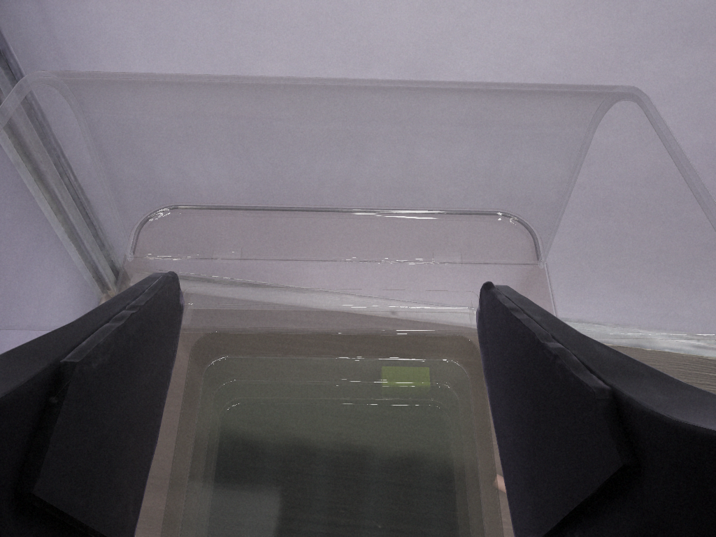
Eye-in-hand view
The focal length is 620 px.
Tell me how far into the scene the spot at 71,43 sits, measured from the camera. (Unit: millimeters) It's 486 millimeters away.
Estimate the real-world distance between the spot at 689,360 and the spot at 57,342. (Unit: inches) Just about 28.7 inches.
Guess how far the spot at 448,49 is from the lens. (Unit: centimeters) Close to 45.1 centimeters.
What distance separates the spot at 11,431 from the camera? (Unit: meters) It's about 0.081 meters away.
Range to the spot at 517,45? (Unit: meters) I'd estimate 0.442 meters.
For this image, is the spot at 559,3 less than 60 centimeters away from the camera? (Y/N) Y
